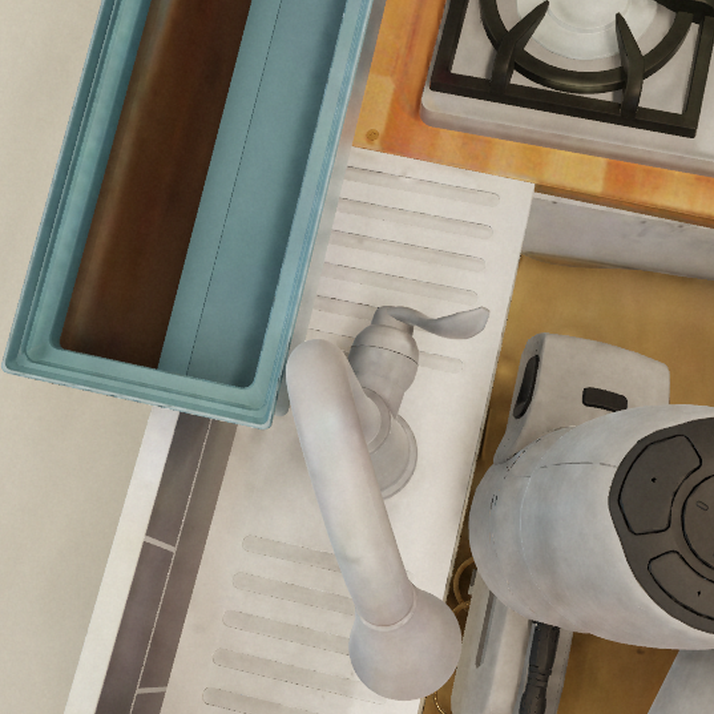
The depth of the tap lever at (392, 334) is 501 millimetres.
The depth of the teal planter box at (222, 255) is 469 millimetres.
Relative to the camera, the tap spout at (416, 626) sits at a depth of 355 millimetres.
The depth of pixel (31, 657) exceeds that of pixel (72, 233) by 705 millimetres.
A string stretched from the tap spout at (416, 626) to pixel (31, 657) would measure 868 millimetres.
